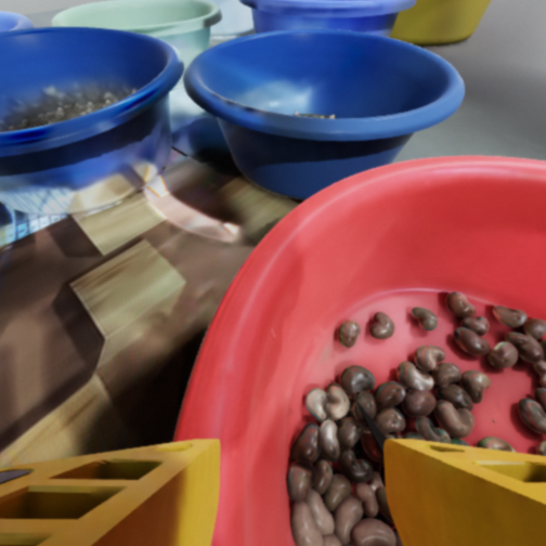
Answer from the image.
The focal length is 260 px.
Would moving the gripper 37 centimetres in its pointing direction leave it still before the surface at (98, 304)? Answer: No.
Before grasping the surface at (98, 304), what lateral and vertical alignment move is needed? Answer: Slide 22.1 centimetres left and 0.7 centimetres up.
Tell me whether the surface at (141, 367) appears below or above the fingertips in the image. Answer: In the image, the surface at (141, 367) is above the fingertips.
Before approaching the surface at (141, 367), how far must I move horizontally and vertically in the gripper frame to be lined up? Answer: The gripper should go 14.4 centimetres left and 5.5 centimetres down.
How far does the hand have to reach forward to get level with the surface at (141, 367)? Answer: Estimated 22.8 centimetres.
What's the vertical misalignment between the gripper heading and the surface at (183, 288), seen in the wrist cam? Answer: Shift 2.7 centimetres up to line up.
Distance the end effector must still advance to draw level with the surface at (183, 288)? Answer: Still 28.0 centimetres.
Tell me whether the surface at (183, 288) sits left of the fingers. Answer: Yes.
